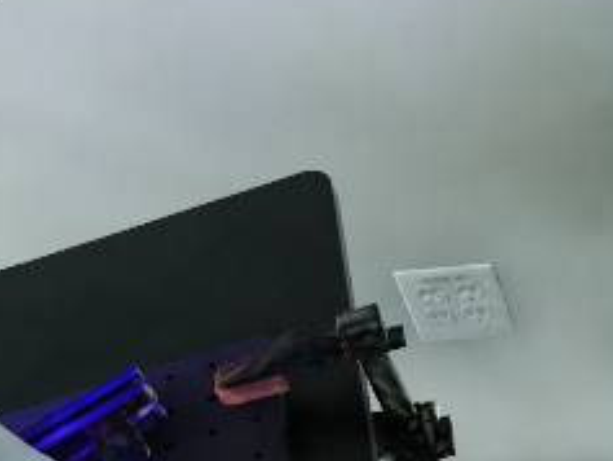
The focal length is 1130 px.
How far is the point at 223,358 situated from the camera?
26.06 inches

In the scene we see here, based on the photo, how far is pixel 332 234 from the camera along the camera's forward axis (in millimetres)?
727

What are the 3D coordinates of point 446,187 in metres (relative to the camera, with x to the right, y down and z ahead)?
(0.149, -0.045, 1.186)

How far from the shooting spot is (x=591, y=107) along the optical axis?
1.069m

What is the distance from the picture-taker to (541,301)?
1277mm

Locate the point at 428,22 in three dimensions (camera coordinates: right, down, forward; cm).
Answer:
(11.4, -19.2, 104.5)

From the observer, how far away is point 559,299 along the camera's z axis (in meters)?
1.268

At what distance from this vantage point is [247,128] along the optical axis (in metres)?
1.190

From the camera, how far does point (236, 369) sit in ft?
2.039

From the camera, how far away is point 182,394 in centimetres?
65.2

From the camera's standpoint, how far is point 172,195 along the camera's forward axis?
128.8cm
